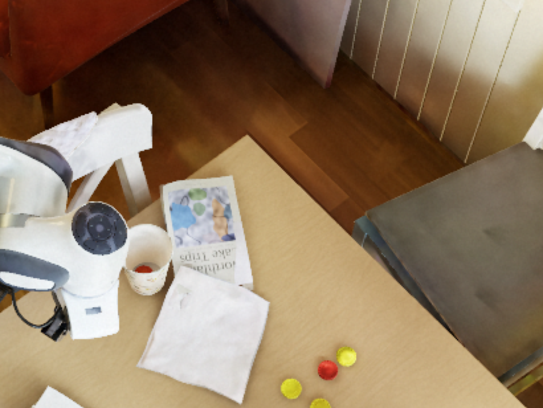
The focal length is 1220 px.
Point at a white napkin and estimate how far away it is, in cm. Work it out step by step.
Position in the image: (188, 342)
Opposite edges: (189, 384), (226, 280)
Size in the image = √((226 − 189)² + (384 − 280)²) = 110 px
Real size ≈ 17.4 cm
Depth = focal length × real size ÷ size in the image = 1220 × 17.4 ÷ 110 = 193.0 cm
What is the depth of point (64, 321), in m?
1.685
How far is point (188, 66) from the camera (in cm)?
308.8
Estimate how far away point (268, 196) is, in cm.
204.8
